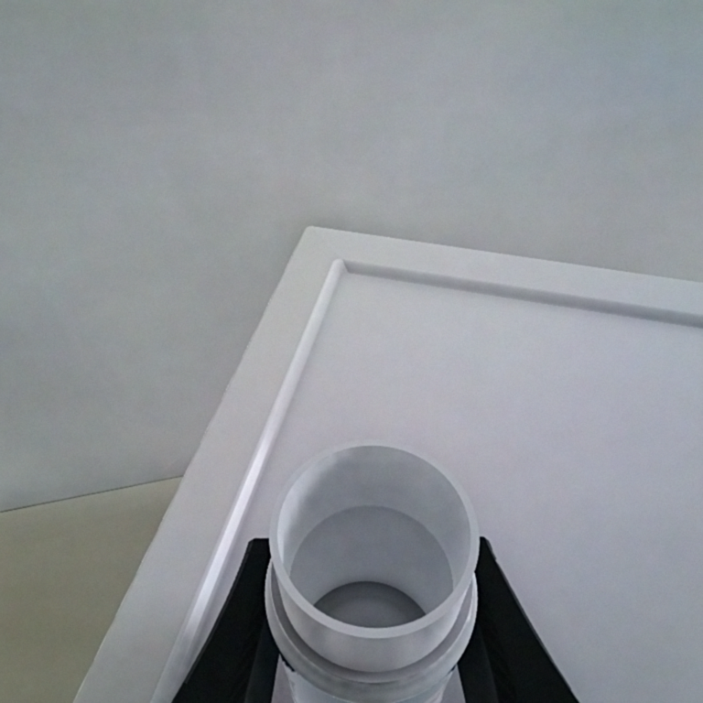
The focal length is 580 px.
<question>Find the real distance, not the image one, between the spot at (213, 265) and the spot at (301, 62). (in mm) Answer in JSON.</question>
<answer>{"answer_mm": 111}</answer>
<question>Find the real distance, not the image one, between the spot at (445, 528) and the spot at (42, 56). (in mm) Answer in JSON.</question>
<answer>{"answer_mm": 224}</answer>
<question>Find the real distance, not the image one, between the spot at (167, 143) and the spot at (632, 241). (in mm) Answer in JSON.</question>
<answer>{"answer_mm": 277}</answer>
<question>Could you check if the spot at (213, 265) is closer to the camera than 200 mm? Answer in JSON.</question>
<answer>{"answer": false}</answer>
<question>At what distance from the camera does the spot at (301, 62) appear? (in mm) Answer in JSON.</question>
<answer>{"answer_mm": 239}</answer>
